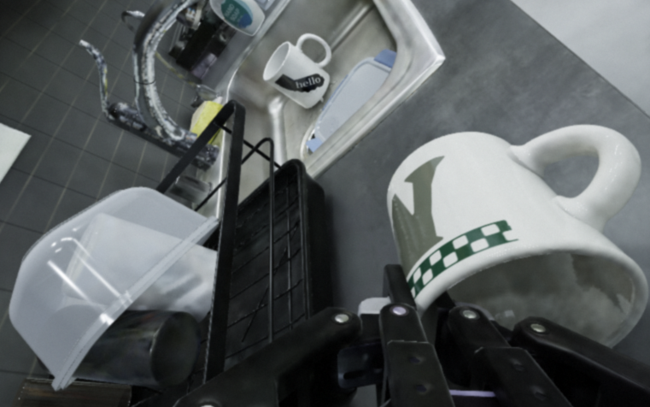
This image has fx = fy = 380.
* **the black dish rack at (231, 197) distance from the white mug at (565, 268):** 19.0 centimetres.
* **the surface at (645, 327) z-depth:** 16.5 centimetres.
* **the faucet spout at (187, 17) ↔ the surface at (641, 136) distance:** 52.5 centimetres.
* **sensor-to-translucent plastic container at (92, 254) distance:** 29.8 centimetres.
* **range to the black dish rack at (231, 197):** 24.9 centimetres.
* **the surface at (648, 155) to the translucent plastic container at (92, 254) straight line:** 36.9 centimetres.
* **which farther the white mug at (565, 268) or the faucet spout at (187, 17):** The faucet spout.
